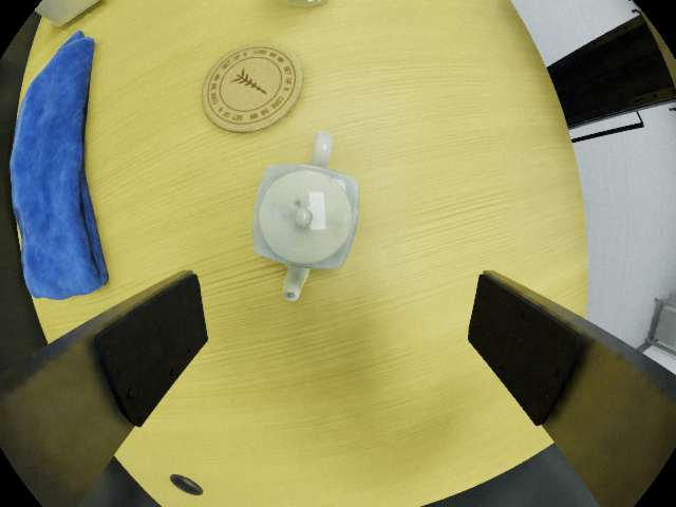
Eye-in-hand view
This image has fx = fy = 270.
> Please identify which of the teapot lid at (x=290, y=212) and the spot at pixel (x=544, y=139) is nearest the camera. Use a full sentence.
Depth-wise, of the teapot lid at (x=290, y=212) and the spot at pixel (x=544, y=139), the nearer is the teapot lid at (x=290, y=212).
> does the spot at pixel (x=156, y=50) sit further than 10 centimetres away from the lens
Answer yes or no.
yes
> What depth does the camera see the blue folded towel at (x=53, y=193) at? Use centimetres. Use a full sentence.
From the viewpoint of this photo, the blue folded towel at (x=53, y=193) is 17.9 centimetres away.
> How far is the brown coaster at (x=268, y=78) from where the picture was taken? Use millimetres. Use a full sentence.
From where the picture was taken, the brown coaster at (x=268, y=78) is about 200 millimetres away.
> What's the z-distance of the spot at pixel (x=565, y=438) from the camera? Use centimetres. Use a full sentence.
Seen from the camera, the spot at pixel (x=565, y=438) lies at a depth of 3.1 centimetres.
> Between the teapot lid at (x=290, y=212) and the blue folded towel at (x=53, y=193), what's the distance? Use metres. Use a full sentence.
Going straight from the teapot lid at (x=290, y=212) to the blue folded towel at (x=53, y=193) covers 0.309 metres.
